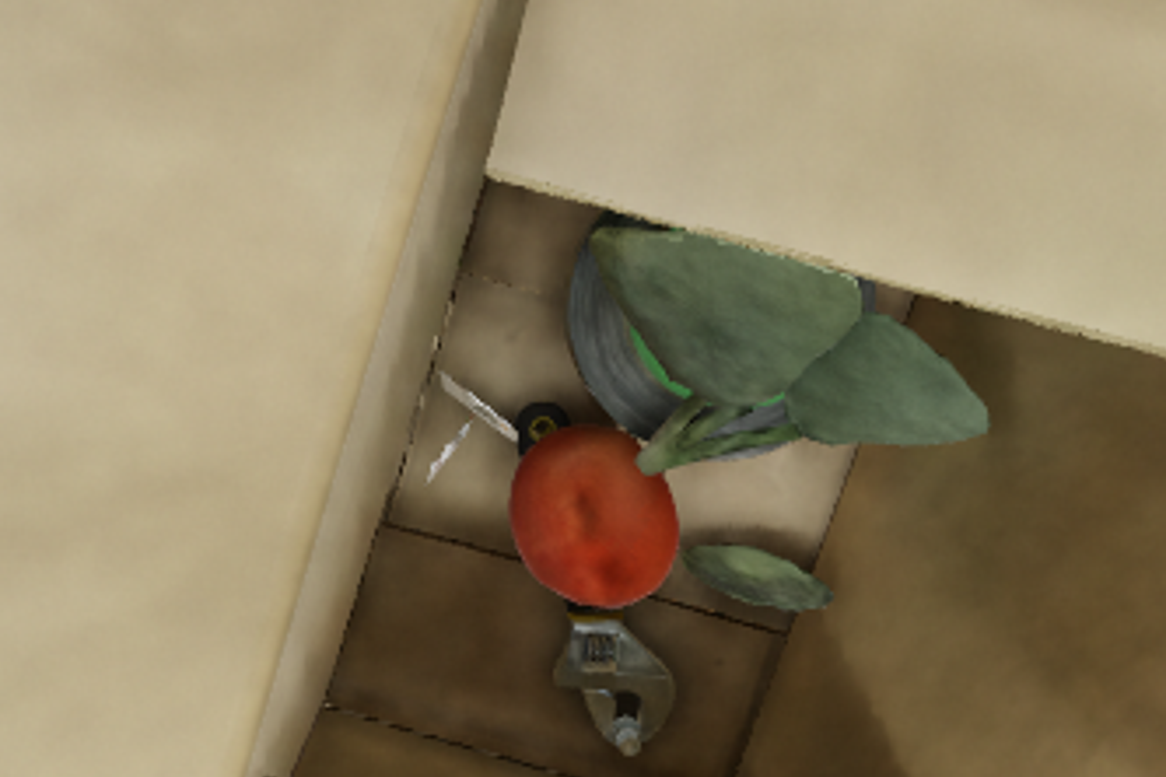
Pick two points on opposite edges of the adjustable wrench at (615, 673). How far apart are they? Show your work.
Physical span ≈ 6.5 cm
Edges: (570, 625), (662, 724)
Span in the image = √((662 - 570)² + (724 - 625)²) = 135 px
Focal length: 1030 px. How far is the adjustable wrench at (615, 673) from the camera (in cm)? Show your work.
Depth = focal length × physical span / span in the image = 1030 × 6.5 / 135 = 49.6 cm
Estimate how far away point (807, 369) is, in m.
0.353
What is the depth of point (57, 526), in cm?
18.5
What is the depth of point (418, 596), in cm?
48.7
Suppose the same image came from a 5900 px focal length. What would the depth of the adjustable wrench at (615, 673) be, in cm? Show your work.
Depth = focal length × physical span / span in the image = 5900 × 6.5 / 135 = 284.1 cm
